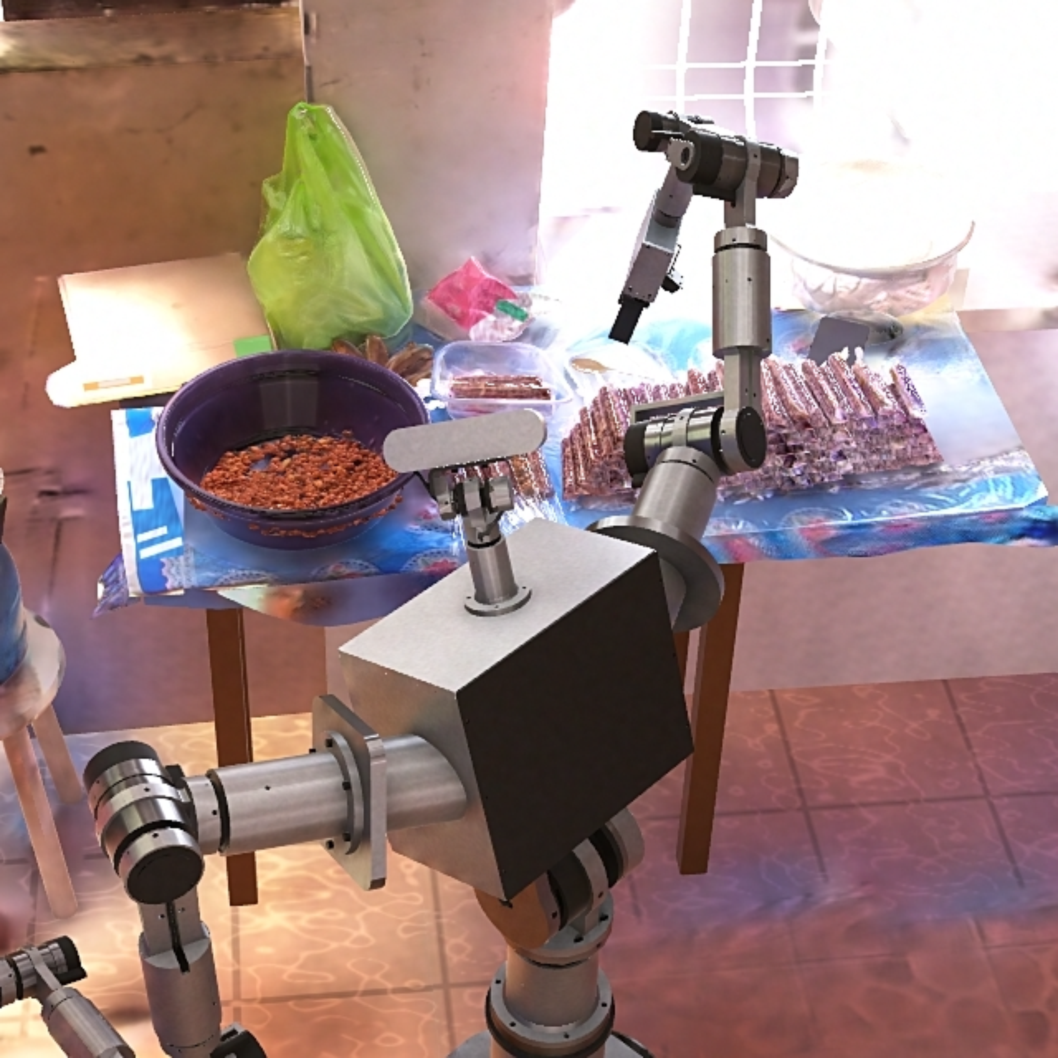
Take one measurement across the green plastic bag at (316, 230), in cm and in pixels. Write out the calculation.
True size: about 19.4 cm
Endpoints: (249, 256), (381, 205)
Apparent size = sqrt((381 - 249)^2 + (256 - 205)^2) = 142 px
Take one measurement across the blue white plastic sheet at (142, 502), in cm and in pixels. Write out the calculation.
True size: about 8.3 cm
Endpoints: (117, 504), (183, 499)
Apparent size = sqrt((183 - 117)^2 + (504 - 499)^2) = 66 px
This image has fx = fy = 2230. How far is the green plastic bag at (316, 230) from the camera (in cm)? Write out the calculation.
Distance from the camera = focal length * true size / apparent size = 2230 * 19.4 / 142 = 304.7 cm
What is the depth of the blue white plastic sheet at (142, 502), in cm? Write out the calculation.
Distance from the camera = focal length * true size / apparent size = 2230 * 8.3 / 66 = 280.4 cm
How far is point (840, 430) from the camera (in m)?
2.86
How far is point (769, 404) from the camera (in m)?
2.83
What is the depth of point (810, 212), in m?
3.22
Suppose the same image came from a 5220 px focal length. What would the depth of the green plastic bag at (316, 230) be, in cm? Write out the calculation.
Distance from the camera = focal length * true size / apparent size = 5220 * 19.4 / 142 = 713.2 cm
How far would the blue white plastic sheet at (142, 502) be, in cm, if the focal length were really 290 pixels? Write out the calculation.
Distance from the camera = focal length * true size / apparent size = 290 * 8.3 / 66 = 36.5 cm
